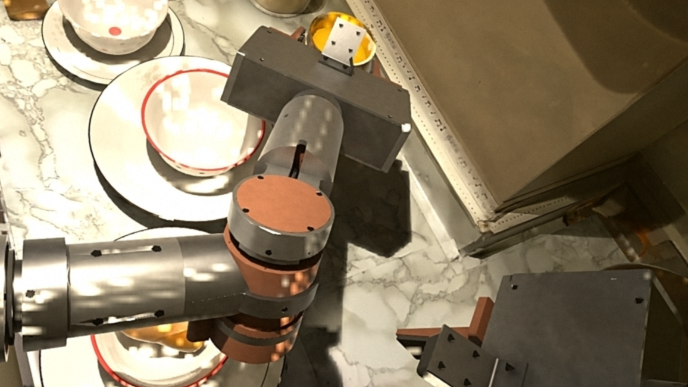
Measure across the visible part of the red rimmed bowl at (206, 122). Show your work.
True size ≈ 11.8 cm
Edge pixels: (163, 76), (234, 166)
Size in pixels = √((234 − 163)² + (166 − 76)²) = 115 px
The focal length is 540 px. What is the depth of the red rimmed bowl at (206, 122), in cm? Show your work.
Depth = focal length × true size / size in pixels = 540 × 11.8 / 115 = 55.4 cm
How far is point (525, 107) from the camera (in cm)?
51.3
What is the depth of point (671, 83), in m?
0.420
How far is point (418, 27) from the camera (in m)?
0.619
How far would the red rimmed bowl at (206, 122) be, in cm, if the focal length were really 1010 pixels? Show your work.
Depth = focal length × true size / size in pixels = 1010 × 11.8 / 115 = 103.6 cm
